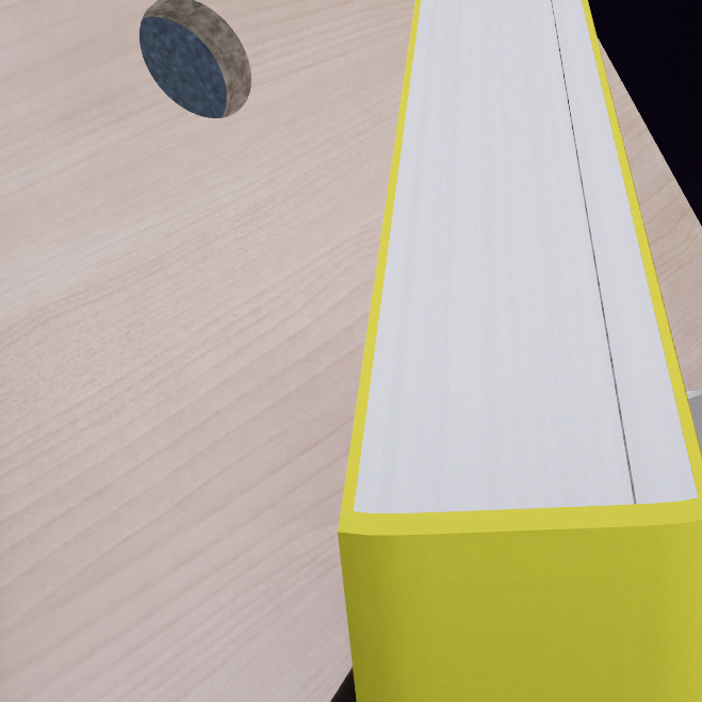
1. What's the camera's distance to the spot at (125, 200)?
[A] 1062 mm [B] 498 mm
B
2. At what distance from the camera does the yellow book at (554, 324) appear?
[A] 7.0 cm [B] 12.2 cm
A
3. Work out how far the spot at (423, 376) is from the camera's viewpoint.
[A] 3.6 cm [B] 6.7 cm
B
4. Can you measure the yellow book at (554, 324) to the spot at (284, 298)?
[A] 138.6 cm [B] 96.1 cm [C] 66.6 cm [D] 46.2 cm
D
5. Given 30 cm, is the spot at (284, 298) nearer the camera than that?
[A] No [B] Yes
A
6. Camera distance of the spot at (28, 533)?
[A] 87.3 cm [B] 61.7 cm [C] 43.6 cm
C
